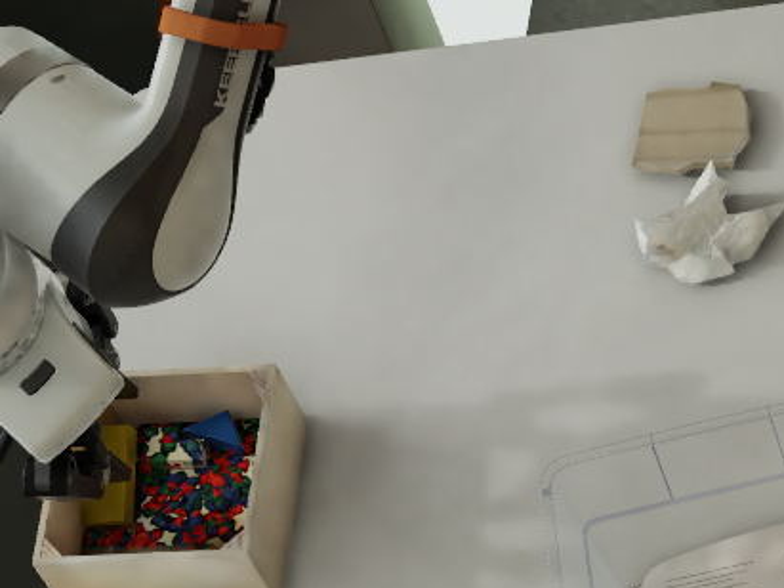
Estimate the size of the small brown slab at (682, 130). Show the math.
Real span ≈ 7.0 cm
Edge pixels: (637, 136), (749, 122)
Apparent span = √((749 - 637)² + (136 - 122)²) = 113 px
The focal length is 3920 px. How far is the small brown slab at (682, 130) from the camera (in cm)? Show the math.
Depth = focal length × real span / apparent span = 3920 × 7.0 / 113 = 242.8 cm
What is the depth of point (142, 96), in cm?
253.0
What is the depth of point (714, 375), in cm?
231.4
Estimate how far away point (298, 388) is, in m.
2.379
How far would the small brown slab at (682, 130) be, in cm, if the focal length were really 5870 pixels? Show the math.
Depth = focal length × real span / apparent span = 5870 × 7.0 / 113 = 363.6 cm
